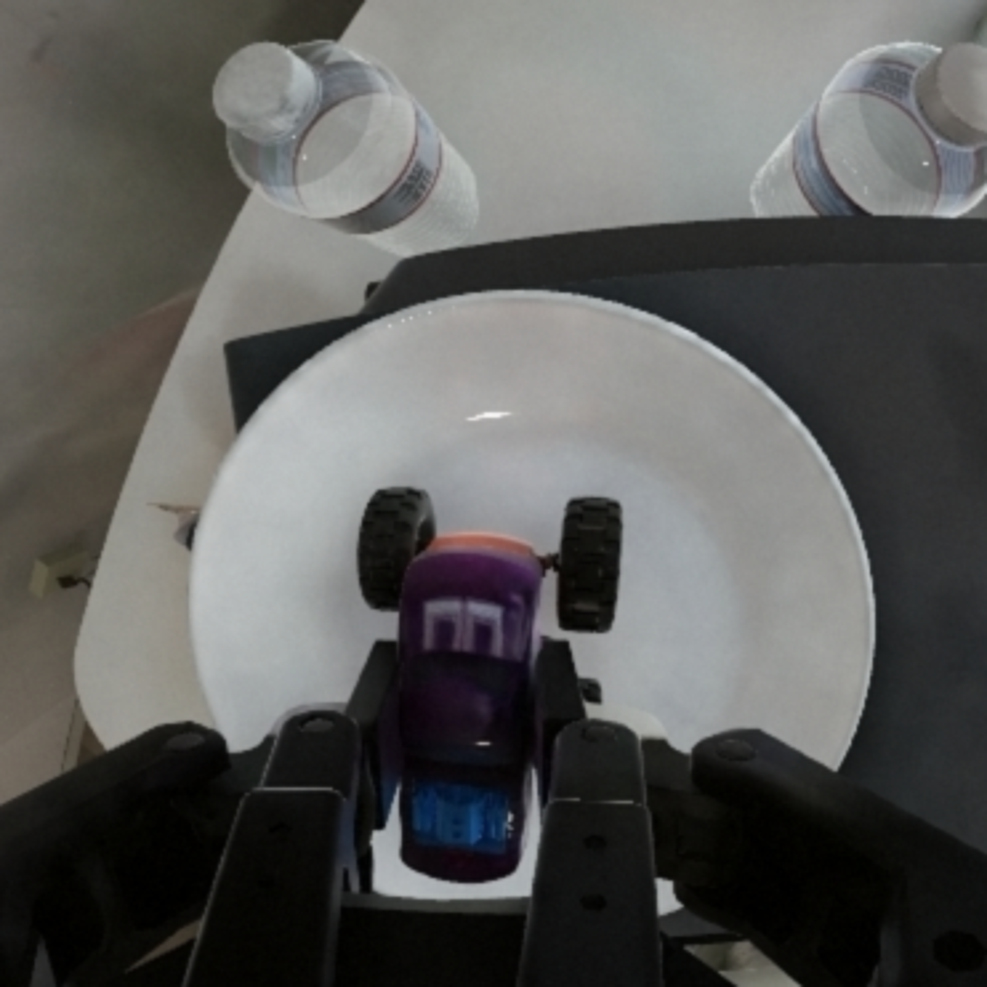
The gripper should point straight at the upright water bottle at column 865, row 144. How far must it move in each in-plane direction?
[a] right by 11 centimetres; down by 14 centimetres [b] left by 11 centimetres; down by 14 centimetres [c] left by 11 centimetres; up by 14 centimetres [d] right by 11 centimetres; up by 14 centimetres
d
Relative to the hand, does the water bottle at column 421, row 184 fall on the left or right?
[a] right [b] left
b
Teleop check — nudging the hand 8 centimetres forward, would it still be short of the upright water bottle at column 865, row 144?
[a] Yes [b] No
b
